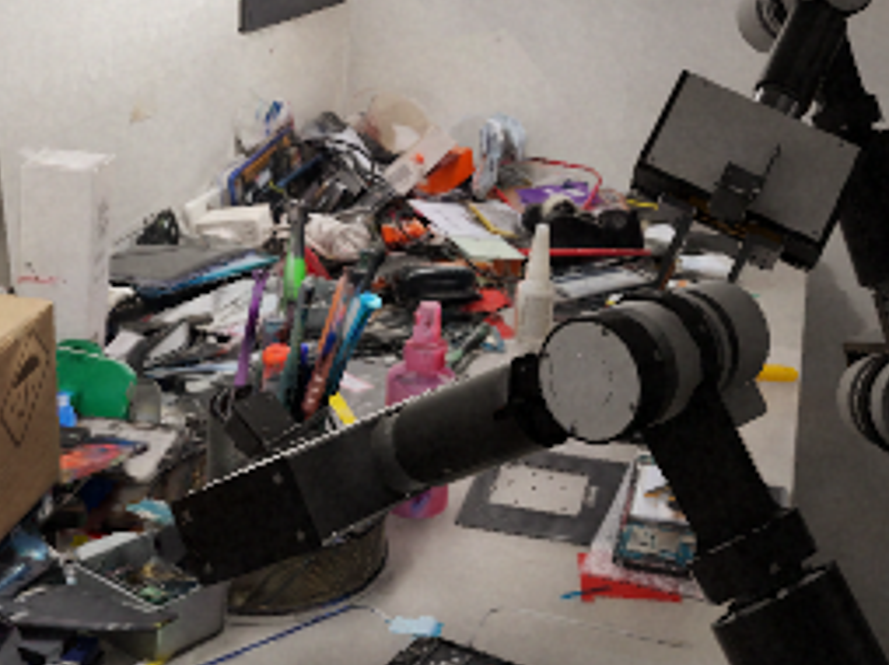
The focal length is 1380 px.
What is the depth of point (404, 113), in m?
1.70
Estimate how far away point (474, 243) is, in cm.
140.7
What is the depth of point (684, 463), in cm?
61.4
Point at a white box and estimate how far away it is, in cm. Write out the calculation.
Pixel: (47, 239)
Endpoints: (18, 246), (111, 251)
Size in pixels = sqrt((111 - 18)^2 + (251 - 246)^2) = 93 px
True size: about 6.5 cm
Distance = focal length * true size / size in pixels = 1380 * 6.5 / 93 = 96.5 cm
